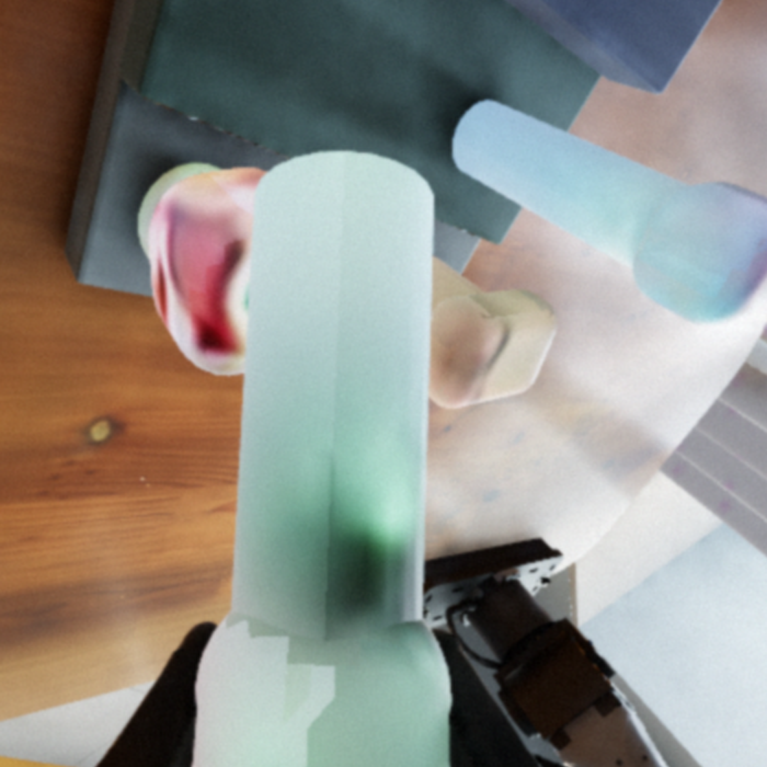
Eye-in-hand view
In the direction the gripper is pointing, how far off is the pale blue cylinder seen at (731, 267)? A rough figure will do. Approximately 3 inches.
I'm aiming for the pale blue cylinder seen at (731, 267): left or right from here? Right.
